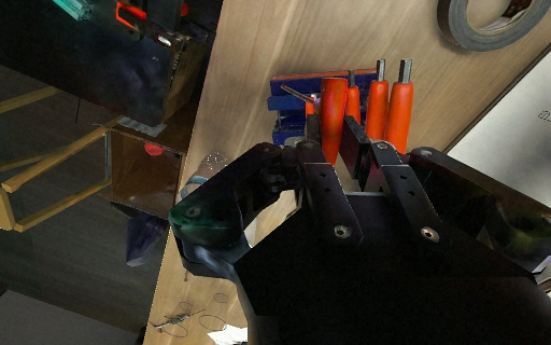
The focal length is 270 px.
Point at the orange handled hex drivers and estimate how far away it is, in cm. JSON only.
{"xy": [398, 120], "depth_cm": 28.3}
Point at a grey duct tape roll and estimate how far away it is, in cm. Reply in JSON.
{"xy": [508, 32], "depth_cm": 38.8}
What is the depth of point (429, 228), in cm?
7.8
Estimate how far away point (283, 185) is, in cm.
12.8
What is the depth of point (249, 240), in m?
0.64
